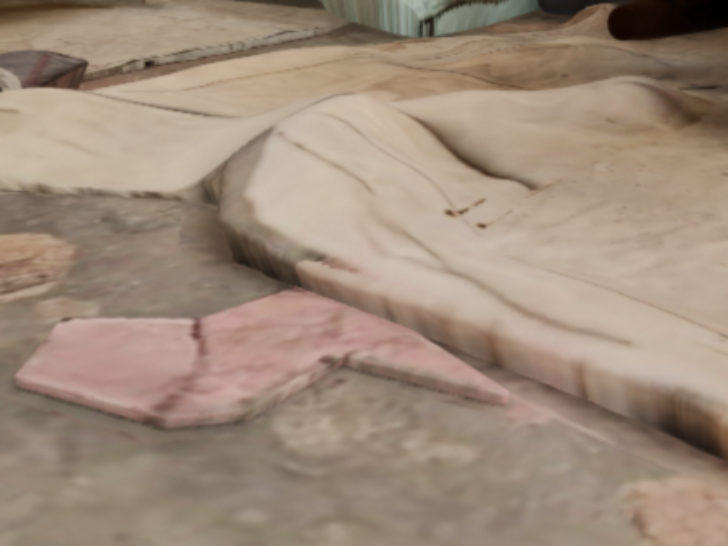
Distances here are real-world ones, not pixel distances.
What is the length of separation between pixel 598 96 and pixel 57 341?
0.329 m

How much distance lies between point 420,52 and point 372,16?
126mm

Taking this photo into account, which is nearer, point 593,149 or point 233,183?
point 233,183

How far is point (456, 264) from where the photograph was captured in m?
0.376

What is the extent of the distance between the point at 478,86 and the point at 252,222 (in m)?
0.321

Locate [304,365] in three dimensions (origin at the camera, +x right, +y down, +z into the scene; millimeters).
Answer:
(-18, 28, 337)

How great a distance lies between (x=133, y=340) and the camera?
0.354 m

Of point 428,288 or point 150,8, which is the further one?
point 150,8

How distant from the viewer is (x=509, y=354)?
34.1cm

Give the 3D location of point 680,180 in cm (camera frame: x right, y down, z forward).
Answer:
(13.0, -3.8, 46.9)

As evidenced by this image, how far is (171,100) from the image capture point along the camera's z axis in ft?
1.994

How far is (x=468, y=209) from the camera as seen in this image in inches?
16.58

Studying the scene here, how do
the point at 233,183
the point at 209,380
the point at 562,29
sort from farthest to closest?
the point at 562,29 → the point at 233,183 → the point at 209,380

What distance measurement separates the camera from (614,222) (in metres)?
0.419

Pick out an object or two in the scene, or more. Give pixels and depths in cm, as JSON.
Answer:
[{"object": "dark brown stick", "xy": [688, 12], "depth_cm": 82.4}, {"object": "flat pink scrap", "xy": [276, 361], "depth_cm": 34.0}]

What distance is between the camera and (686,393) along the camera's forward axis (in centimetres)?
29.7

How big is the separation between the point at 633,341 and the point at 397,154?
0.553 ft

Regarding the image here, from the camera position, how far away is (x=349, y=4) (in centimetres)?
92.4
